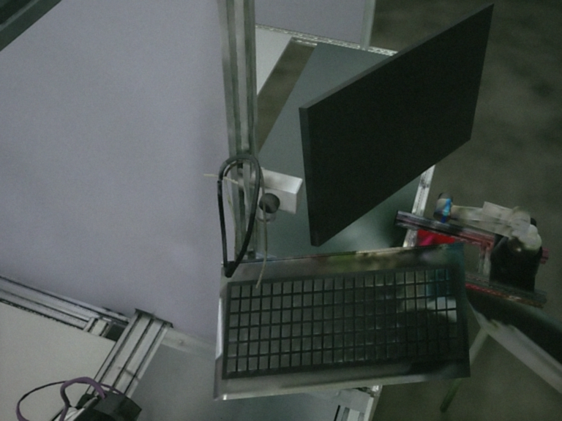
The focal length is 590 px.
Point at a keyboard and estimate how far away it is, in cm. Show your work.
Pixel: (254, 335)
Opposite edges: (224, 330), (461, 311)
Apparent size = √((461 - 224)² + (330 - 311)²) = 238 px
Real size ≈ 34.8 cm
Depth = focal length · real size / apparent size = 590 · 34.8 / 238 = 86.3 cm
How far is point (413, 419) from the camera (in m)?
1.93
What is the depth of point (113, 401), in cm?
74.2
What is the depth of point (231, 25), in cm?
62.4
